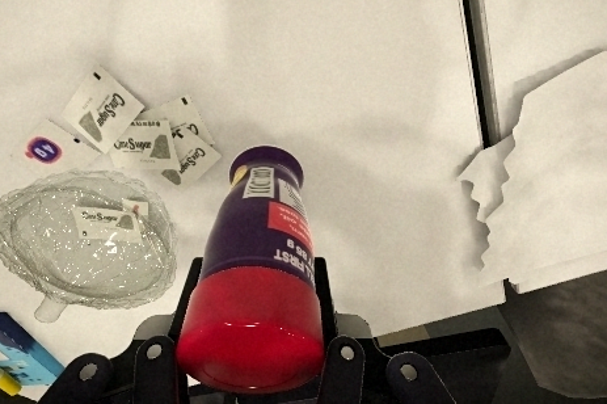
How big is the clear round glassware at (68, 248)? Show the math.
Actual size ~ 12.2 cm
Edges: (1, 260), (161, 233)
Size in pixels = sqrt((161 - 1)**2 + (260 - 233)**2) = 162 px
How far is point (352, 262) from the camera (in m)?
0.31
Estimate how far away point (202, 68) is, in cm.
19.5
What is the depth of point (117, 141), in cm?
22.1
